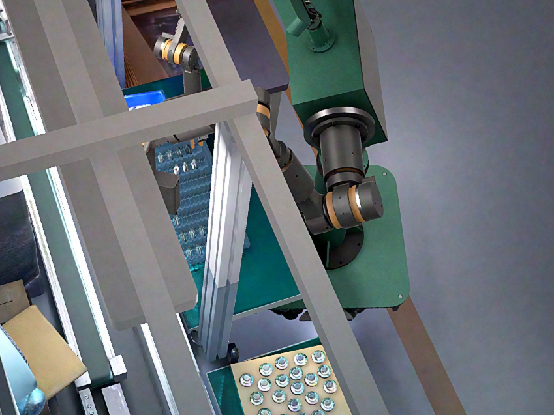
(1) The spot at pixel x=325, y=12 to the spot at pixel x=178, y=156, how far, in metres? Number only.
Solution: 0.56
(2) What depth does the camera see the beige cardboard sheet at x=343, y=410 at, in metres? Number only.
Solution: 2.64
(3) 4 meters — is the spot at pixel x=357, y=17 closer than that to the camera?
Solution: Yes
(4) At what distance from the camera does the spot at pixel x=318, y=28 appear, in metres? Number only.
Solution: 2.56
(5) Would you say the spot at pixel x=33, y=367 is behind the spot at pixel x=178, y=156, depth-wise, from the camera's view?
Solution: No
